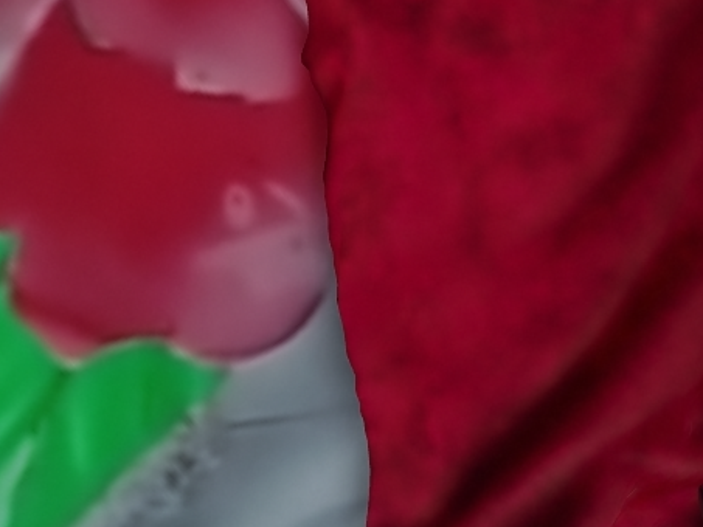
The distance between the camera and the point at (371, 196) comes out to 130 millimetres.
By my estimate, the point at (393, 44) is 130 millimetres from the camera.
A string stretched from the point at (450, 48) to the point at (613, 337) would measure 64 millimetres.
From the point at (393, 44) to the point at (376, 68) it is 6 millimetres.
